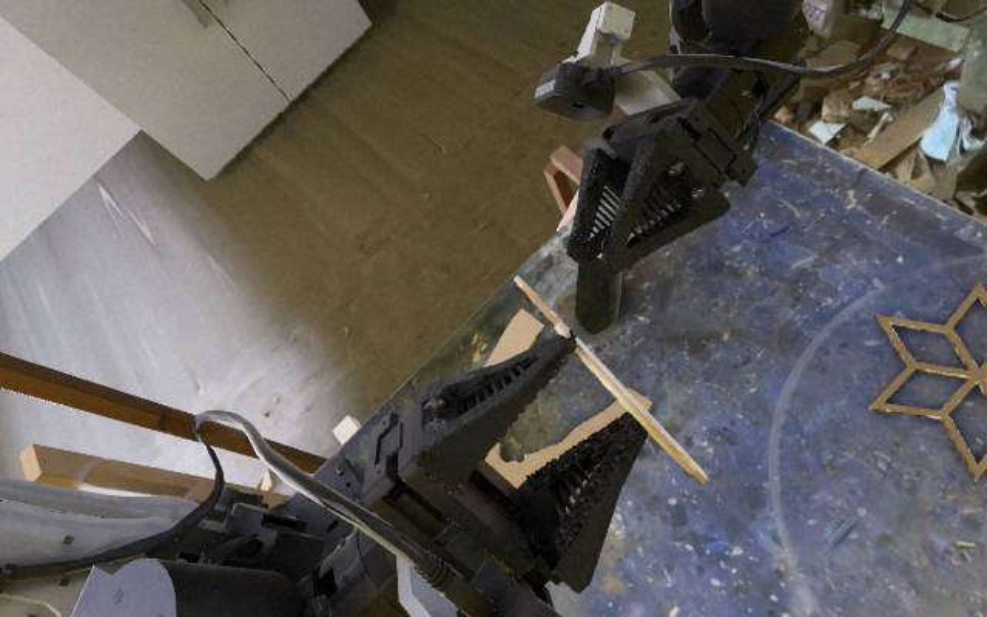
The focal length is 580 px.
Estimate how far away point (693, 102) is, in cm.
33.5
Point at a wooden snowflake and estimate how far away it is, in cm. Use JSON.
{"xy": [972, 380], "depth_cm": 45.5}
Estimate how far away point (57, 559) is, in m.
0.269
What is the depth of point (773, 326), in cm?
52.8
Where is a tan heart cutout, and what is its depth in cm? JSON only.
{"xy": [699, 474], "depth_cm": 25.5}
